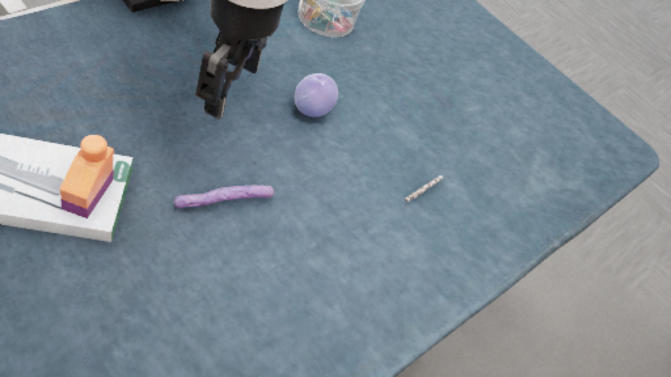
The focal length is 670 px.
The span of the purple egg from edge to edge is 6.0cm.
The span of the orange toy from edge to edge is 4.3cm.
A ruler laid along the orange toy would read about 7.9cm.
